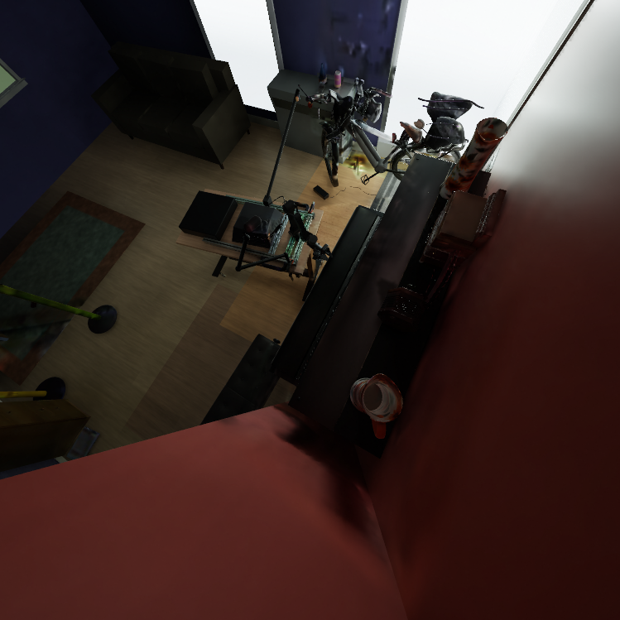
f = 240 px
[request] distance camera the black piano key lid located at x=300, y=349
Measure in centimetres. Roughly is fine.
[reply] Roughly 159 centimetres
[request] distance camera the mottled cylinder located at x=488, y=127
Measure in centimetres. Roughly is fine.
[reply] Roughly 101 centimetres
[request] distance camera the dark brown box located at x=462, y=232
Measure in centimetres. Roughly is fine.
[reply] Roughly 96 centimetres
[request] distance camera the pitcher located at x=381, y=396
Measure in centimetres. Roughly is fine.
[reply] Roughly 101 centimetres
[request] distance camera the bicycle located at x=444, y=127
Measure in centimetres. Roughly is fine.
[reply] Roughly 199 centimetres
[request] distance camera the flat black box located at x=217, y=215
Measure in centimetres. Roughly is fine.
[reply] Roughly 199 centimetres
[request] What distance separates the spot at pixel x=149, y=530 from the camera? Measure in centimetres. Roughly is fine.
[reply] Roughly 33 centimetres
